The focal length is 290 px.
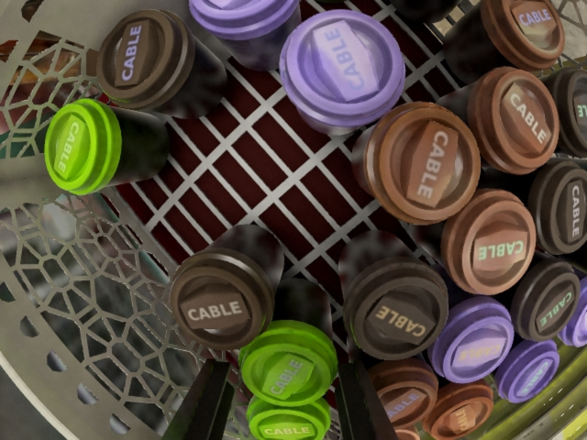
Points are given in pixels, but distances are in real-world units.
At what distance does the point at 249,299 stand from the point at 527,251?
0.427 ft

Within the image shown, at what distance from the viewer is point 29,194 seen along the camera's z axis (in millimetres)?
116

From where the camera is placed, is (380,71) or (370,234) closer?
(380,71)

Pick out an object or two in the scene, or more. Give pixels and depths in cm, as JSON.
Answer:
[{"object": "dark brown tube", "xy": [245, 265], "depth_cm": 12.1}, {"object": "purple tube", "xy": [335, 93], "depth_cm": 9.9}, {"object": "green-lidded canister", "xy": [271, 363], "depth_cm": 12.6}, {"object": "white basket", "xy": [23, 359], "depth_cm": 6.7}]

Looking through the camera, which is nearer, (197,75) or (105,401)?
(105,401)

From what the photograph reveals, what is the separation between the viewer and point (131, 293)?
0.146 m

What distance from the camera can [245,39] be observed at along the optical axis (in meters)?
0.111

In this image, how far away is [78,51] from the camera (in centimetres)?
8.9

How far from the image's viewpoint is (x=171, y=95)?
115 millimetres

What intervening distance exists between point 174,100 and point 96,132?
0.041 meters

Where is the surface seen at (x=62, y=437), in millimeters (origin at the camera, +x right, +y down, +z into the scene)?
(-117, 111, 81)

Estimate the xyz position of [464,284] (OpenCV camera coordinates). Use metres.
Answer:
(0.080, 0.030, 0.115)

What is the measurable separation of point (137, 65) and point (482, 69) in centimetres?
17.9

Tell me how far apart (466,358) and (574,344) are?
97mm

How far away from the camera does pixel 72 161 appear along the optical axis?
0.111 meters

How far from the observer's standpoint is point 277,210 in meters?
0.186

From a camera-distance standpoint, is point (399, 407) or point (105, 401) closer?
point (105, 401)

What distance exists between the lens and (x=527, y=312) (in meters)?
0.111
